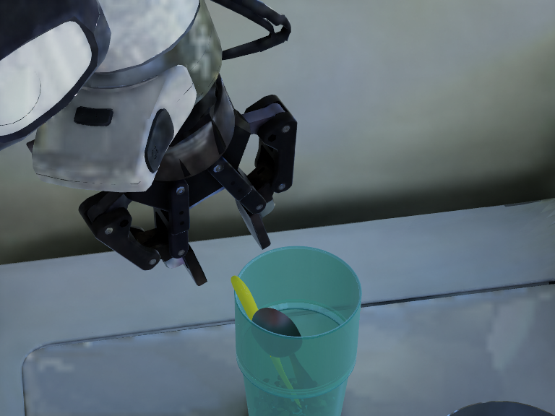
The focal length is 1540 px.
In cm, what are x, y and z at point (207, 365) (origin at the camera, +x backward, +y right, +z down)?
(-116.3, -5.3, 11.9)

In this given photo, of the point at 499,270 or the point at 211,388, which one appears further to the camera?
the point at 499,270

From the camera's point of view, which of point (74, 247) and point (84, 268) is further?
point (74, 247)

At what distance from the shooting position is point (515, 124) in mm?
1305

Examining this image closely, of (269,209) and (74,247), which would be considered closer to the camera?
(269,209)

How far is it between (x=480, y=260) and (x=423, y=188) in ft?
0.381

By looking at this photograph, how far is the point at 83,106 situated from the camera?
79.8 centimetres

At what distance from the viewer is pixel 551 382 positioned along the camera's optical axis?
1.157 metres

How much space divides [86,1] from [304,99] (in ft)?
1.739

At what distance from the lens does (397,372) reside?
3.800 ft

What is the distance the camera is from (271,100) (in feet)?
3.029

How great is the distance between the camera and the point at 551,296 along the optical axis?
122.2 centimetres

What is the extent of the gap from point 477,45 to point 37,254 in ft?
1.346

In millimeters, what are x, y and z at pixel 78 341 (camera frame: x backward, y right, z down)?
(-1186, -153, 103)

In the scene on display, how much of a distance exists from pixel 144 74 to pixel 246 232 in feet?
1.834

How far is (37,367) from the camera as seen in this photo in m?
1.163

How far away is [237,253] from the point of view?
4.104ft

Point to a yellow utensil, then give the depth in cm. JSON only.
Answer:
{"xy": [247, 304], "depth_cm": 99.9}
